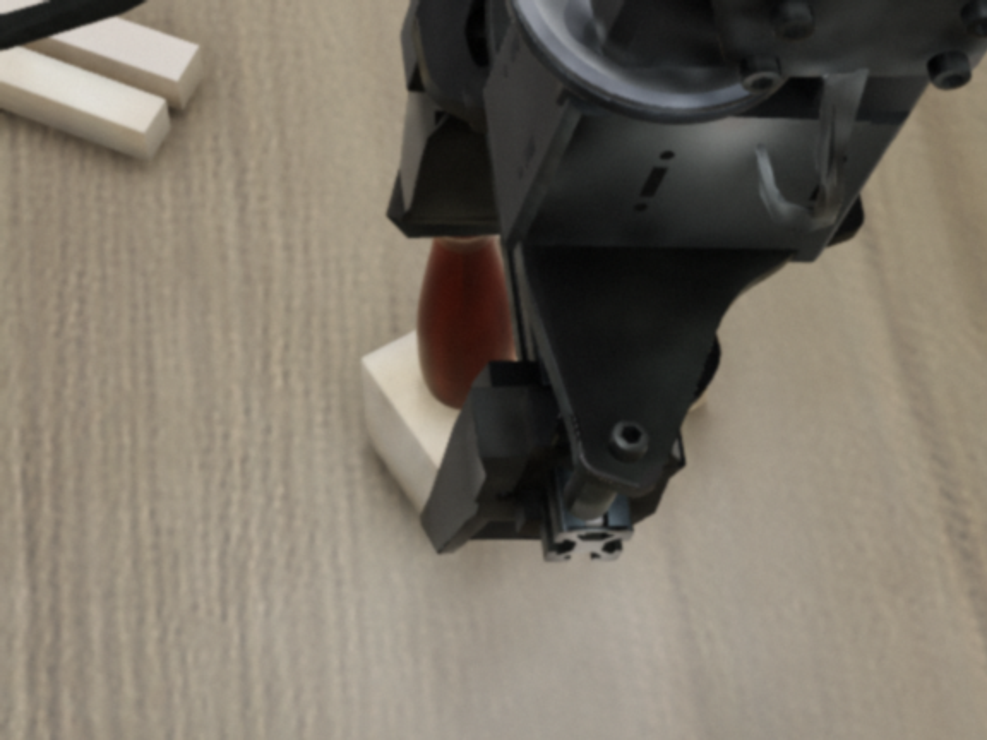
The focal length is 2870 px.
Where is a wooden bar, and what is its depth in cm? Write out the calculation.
Pixel: (53, 100)
Endpoints: (69, 133), (92, 72)
Apparent size = √((92 - 69)² + (133 - 72)²) = 65 px
Real size ≈ 1.4 cm
Distance from the camera = focal length · real size / apparent size = 2870 · 1.4 / 65 = 61.8 cm
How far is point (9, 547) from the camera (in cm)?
55.9
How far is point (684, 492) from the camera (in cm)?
57.2
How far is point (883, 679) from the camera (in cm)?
55.1
